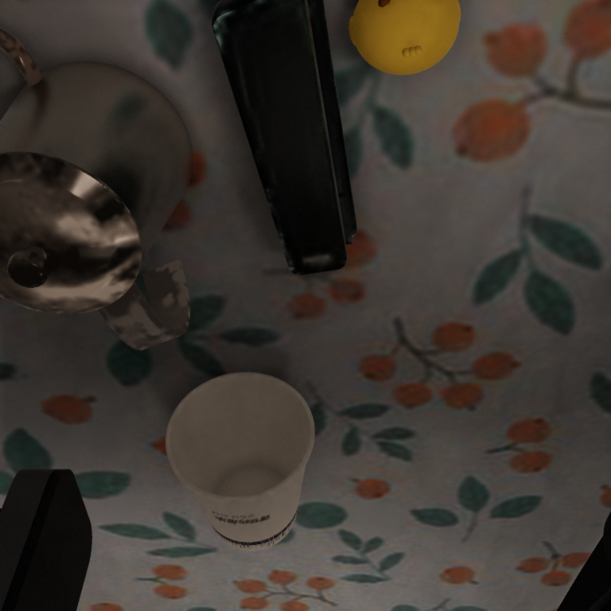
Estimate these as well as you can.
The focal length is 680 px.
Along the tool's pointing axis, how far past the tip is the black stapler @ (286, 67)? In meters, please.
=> Still 0.151 m.
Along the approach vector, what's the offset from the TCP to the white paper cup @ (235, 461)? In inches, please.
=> Around 7.5 in forward.
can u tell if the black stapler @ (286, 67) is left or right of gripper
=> left
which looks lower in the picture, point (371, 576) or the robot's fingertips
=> Point (371, 576) is lower in the picture.
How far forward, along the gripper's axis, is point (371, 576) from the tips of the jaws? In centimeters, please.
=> Point (371, 576): 19.5 cm.
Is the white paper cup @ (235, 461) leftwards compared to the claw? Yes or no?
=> yes
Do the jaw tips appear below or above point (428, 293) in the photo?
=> The jaw tips appear below point (428, 293) in the photo.
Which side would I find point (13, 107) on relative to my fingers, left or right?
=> left
